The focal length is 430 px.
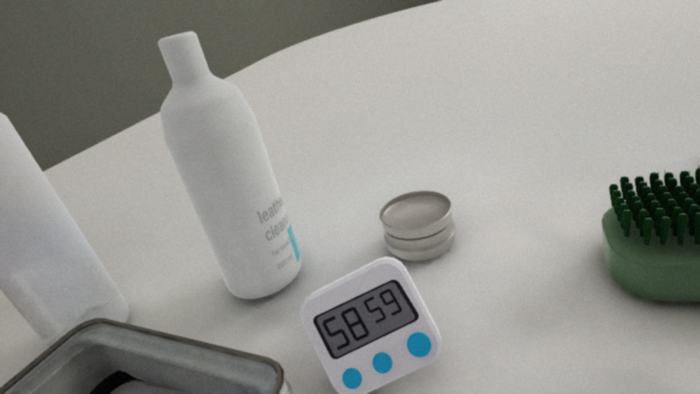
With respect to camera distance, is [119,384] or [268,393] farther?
[119,384]

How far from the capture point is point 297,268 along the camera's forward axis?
34.1 centimetres

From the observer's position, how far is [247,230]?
30.2 cm

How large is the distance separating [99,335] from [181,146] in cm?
11.8

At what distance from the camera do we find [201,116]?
0.878 feet

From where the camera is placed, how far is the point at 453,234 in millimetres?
331

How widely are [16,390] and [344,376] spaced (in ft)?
0.537

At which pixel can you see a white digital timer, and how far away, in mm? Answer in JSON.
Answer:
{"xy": [366, 338], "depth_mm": 224}

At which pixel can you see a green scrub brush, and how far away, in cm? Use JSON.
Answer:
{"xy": [643, 257], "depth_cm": 24.2}

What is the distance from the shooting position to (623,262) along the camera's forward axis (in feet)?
0.818

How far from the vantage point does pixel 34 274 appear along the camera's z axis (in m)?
0.289

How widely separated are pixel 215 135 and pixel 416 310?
16.1 centimetres

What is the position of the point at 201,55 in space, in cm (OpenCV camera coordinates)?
(-9.4, -9.0, 27.6)

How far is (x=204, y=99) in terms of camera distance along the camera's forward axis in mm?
268

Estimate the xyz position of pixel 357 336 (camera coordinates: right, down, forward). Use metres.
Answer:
(0.004, 0.072, 0.224)

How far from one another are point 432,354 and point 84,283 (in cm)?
25.1

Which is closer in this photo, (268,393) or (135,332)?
(268,393)

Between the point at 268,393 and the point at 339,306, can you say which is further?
the point at 339,306

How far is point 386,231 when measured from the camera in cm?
33.2
